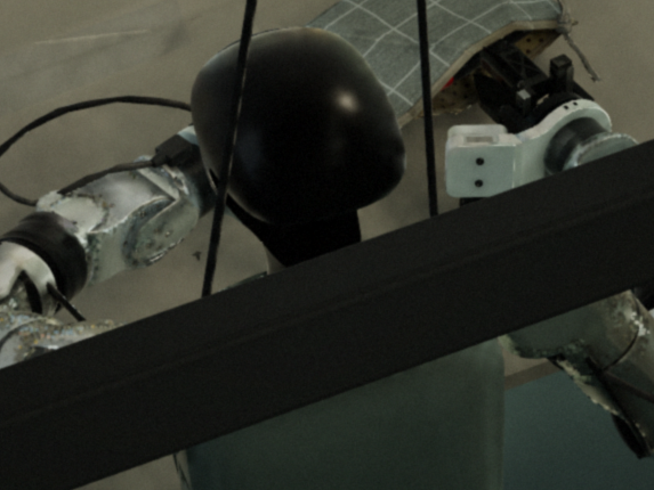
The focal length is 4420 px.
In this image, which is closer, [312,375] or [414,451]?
[312,375]

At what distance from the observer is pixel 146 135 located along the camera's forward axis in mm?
3202

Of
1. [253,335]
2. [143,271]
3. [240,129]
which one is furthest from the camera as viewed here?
[143,271]

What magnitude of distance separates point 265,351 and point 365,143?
922mm

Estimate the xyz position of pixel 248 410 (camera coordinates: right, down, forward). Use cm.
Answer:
(-2.9, 6.2, 164.9)

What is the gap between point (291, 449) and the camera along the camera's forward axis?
2691 mm

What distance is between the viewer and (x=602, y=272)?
66.15 inches

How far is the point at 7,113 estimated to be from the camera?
3.217 m

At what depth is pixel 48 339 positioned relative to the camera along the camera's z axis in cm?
270.4

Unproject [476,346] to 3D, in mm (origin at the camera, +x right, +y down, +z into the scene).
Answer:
(92, 63, 2711)

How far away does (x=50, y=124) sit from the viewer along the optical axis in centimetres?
321.0

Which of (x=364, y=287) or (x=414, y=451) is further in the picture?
(x=414, y=451)

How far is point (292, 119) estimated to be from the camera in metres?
2.552

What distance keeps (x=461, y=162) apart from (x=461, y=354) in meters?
0.359

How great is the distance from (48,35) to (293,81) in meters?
0.726

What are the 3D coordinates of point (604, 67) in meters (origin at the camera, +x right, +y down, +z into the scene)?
(0.202, -0.130, 3.230)

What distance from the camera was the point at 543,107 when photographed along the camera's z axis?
10.033 ft

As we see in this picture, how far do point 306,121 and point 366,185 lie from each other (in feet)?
0.170

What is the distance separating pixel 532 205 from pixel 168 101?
4.288 feet

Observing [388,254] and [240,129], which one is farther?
[240,129]

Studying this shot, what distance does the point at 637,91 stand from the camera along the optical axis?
3.215 metres

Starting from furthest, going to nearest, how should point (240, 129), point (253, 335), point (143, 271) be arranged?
point (143, 271) → point (240, 129) → point (253, 335)

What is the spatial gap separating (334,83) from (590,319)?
0.286m
